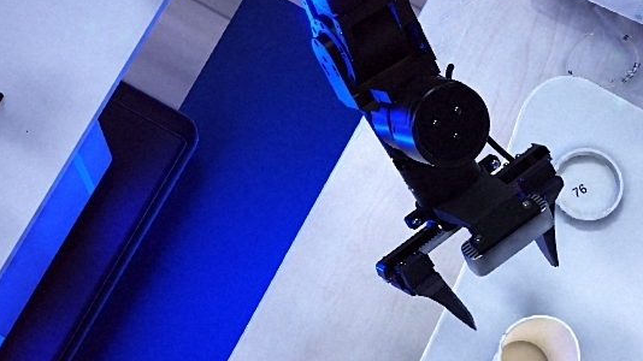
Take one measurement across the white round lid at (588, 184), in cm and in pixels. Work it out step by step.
Physical span: about 6.7 cm
Edge pixels: (587, 148), (590, 220)
Apparent span = sqrt((590 - 587)^2 + (220 - 148)^2) = 72 px
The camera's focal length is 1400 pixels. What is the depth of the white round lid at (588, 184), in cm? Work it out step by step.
Distance from the camera = focal length * physical span / apparent span = 1400 * 6.7 / 72 = 130.3 cm
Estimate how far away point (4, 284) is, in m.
1.676
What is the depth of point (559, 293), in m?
1.253
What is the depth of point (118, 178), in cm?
188.1
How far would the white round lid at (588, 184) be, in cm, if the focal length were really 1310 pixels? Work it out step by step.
Distance from the camera = focal length * physical span / apparent span = 1310 * 6.7 / 72 = 121.9 cm
